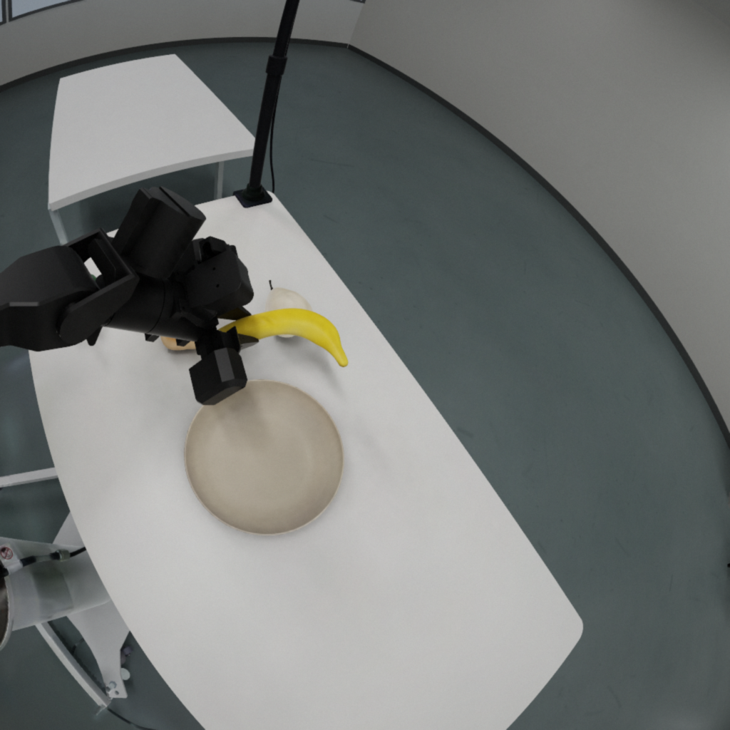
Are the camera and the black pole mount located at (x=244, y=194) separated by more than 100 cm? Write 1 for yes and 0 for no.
0
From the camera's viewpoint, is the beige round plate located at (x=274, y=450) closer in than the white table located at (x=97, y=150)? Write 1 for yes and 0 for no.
1
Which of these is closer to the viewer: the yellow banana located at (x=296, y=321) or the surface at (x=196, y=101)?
the yellow banana located at (x=296, y=321)
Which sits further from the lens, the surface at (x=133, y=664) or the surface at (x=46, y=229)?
the surface at (x=46, y=229)
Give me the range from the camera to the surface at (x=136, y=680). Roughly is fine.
approximately 68 cm
